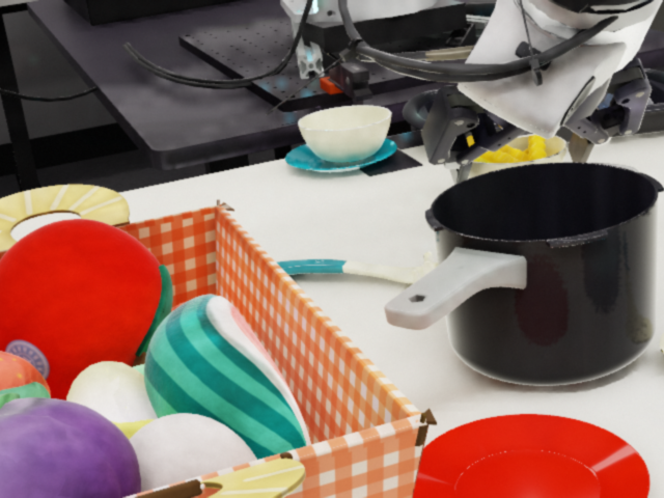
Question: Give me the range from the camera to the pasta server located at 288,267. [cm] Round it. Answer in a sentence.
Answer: The pasta server located at 288,267 has a depth from the camera of 70 centimetres.

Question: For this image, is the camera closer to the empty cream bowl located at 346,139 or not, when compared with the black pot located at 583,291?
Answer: Nope

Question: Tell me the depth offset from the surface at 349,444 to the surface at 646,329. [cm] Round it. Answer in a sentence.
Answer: The distance from the camera to the surface at 646,329 exceeds that to the surface at 349,444 by 21 centimetres.

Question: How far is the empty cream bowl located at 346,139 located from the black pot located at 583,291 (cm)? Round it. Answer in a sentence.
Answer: As the crow flies, the empty cream bowl located at 346,139 to the black pot located at 583,291 is 43 centimetres.

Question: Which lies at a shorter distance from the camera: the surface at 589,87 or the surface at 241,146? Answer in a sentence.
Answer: Measured from the camera, the closer of the surface at 589,87 and the surface at 241,146 is the surface at 589,87.

